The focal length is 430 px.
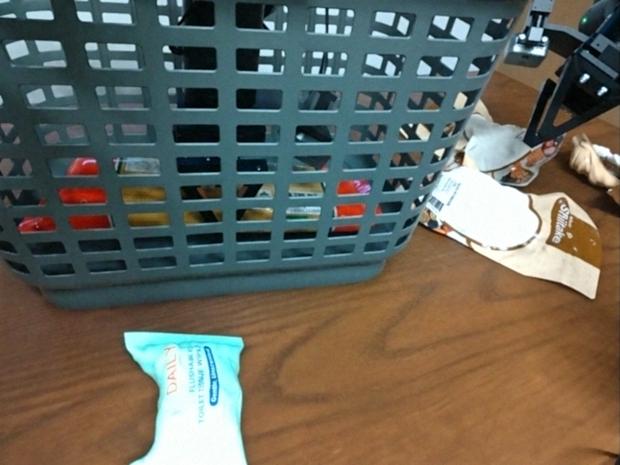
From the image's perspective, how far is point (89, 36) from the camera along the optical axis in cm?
21.0

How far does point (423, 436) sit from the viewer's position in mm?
298

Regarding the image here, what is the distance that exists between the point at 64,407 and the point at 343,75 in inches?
11.15

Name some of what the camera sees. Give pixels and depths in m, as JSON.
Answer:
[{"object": "grey plastic basket", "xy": [79, 269], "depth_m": 0.314}]

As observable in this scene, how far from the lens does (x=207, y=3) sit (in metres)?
0.280

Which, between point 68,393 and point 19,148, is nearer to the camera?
point 19,148

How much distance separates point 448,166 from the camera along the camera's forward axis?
521mm

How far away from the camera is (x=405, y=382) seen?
33.0 cm

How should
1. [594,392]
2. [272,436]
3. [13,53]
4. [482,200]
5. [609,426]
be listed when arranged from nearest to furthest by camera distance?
[272,436], [609,426], [594,392], [482,200], [13,53]

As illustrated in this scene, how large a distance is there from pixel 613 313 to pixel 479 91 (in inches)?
10.79

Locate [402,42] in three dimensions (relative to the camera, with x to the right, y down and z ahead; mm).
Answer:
(53, -109, 246)

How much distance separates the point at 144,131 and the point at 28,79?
1.351ft

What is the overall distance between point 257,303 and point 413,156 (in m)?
0.365

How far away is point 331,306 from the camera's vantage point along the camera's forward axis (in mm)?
384

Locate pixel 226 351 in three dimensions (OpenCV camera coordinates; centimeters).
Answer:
(-5.9, 8.3, 30.0)

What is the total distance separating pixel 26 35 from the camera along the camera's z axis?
8.04 inches

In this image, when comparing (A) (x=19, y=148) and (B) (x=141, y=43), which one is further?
(A) (x=19, y=148)

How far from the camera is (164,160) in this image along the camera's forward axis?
0.870 feet
